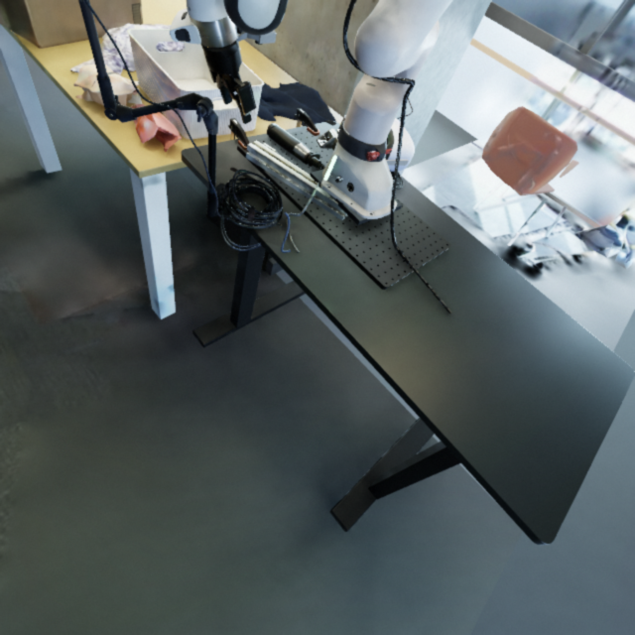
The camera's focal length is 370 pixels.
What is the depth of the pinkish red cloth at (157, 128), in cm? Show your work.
True size ≈ 10.0 cm
Opposite edges: (144, 142), (167, 119)
Size in pixels = √((167 - 144)² + (142 - 119)²) = 33 px
Depth = focal length × true size / size in pixels = 370 × 10.0 / 33 = 112.1 cm
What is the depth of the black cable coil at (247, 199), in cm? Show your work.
True size ≈ 15.3 cm
Opposite edges: (224, 187), (281, 216)
Size in pixels = √((281 - 224)² + (216 - 187)²) = 64 px
Depth = focal length × true size / size in pixels = 370 × 15.3 / 64 = 88.5 cm
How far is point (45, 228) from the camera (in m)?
1.798
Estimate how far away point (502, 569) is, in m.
1.447
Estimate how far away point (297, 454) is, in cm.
149.3
